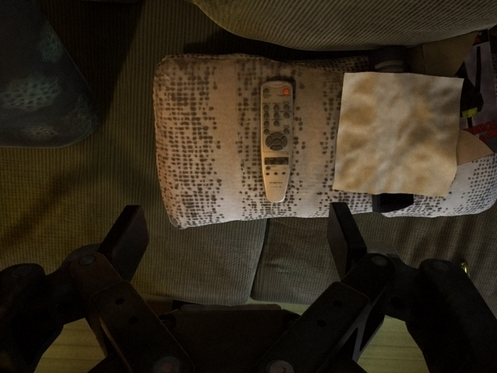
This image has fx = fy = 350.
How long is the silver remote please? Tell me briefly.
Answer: I make the silver remote about 170 millimetres.
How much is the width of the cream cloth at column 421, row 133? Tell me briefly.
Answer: I'd estimate 159 millimetres.
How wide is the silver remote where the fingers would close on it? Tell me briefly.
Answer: I'd estimate 46 millimetres.
